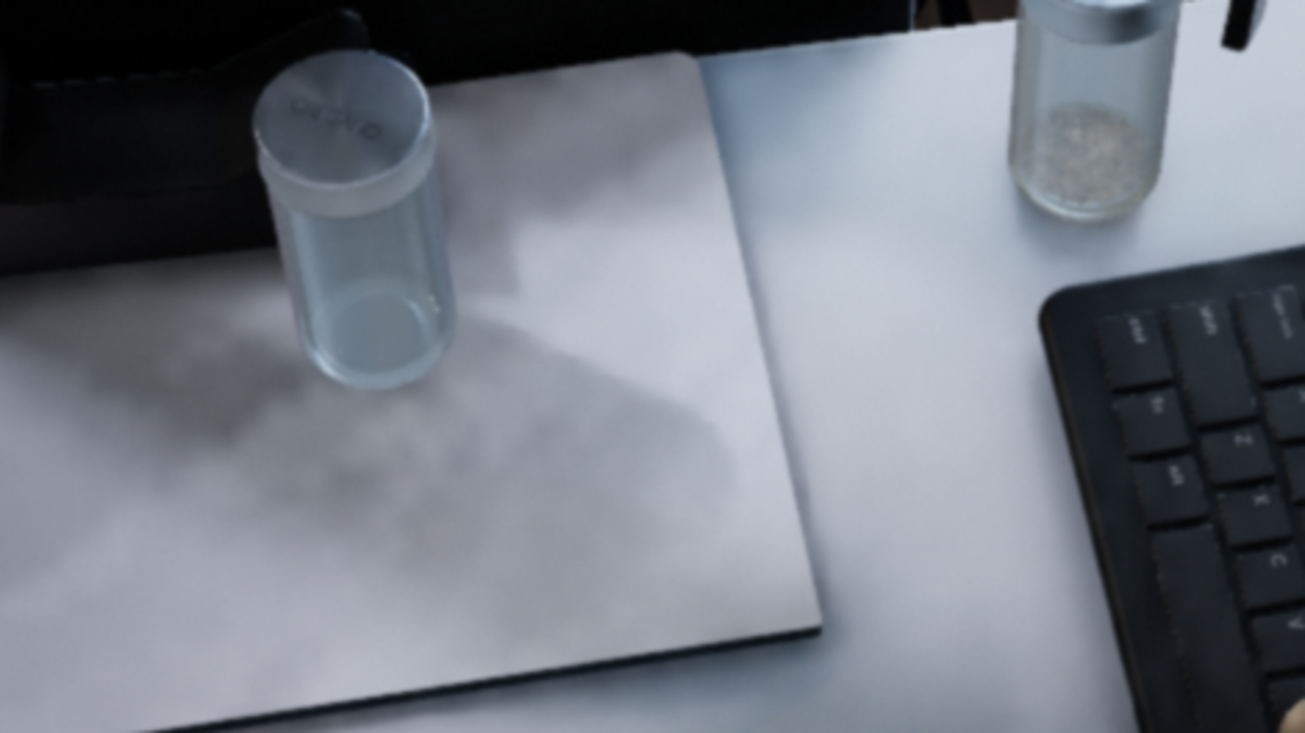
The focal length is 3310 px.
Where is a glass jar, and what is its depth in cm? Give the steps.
Position in the image: (362, 334)
Edges: (289, 293), (449, 269)
Size in the image = √((449 - 289)² + (293 - 269)²) = 162 px
Physical size ≈ 4.2 cm
Distance = focal length × physical size / size in the image = 3310 × 4.2 / 162 = 85.8 cm
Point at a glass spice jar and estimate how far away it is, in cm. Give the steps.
Position in the image: (1095, 95)
Edges: (1010, 108), (1165, 119)
Size in the image = √((1165 - 1010)² + (119 - 108)²) = 155 px
Physical size ≈ 4.2 cm
Distance = focal length × physical size / size in the image = 3310 × 4.2 / 155 = 89.7 cm
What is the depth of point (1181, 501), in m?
0.84
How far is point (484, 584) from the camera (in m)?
0.84
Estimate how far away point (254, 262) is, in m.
0.91
